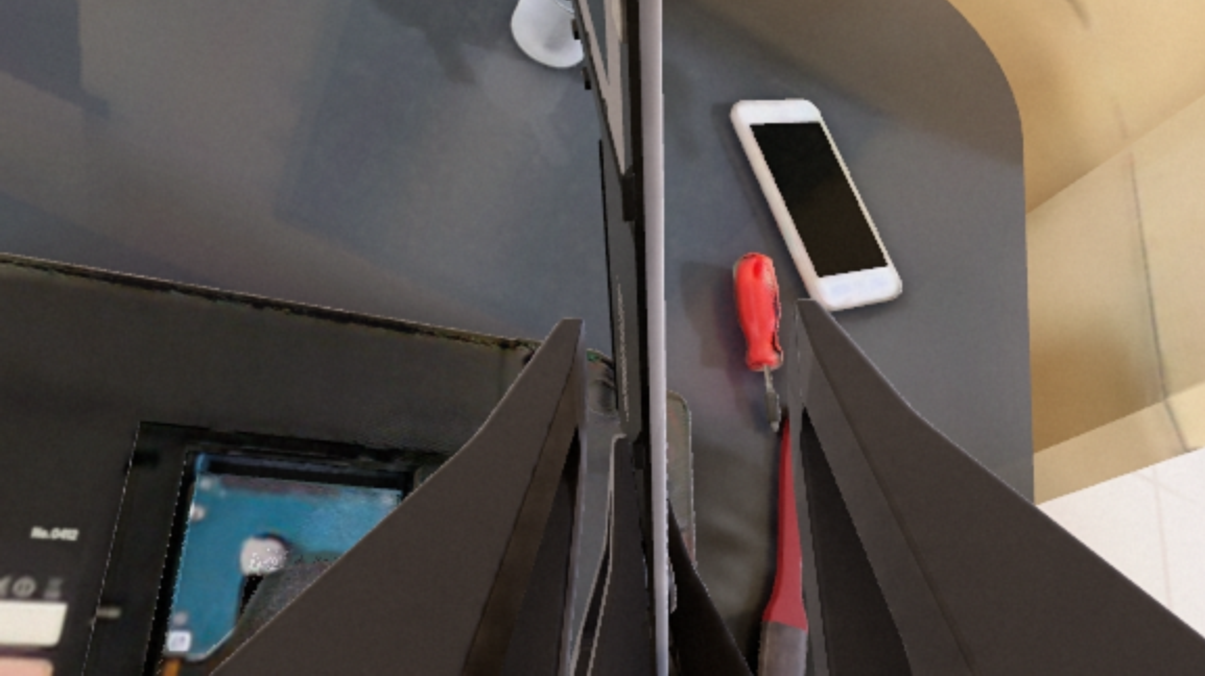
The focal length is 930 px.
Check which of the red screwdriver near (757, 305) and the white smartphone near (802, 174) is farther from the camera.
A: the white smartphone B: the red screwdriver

A: the white smartphone

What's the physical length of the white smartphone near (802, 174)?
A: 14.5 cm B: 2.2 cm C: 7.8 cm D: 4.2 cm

A: 14.5 cm

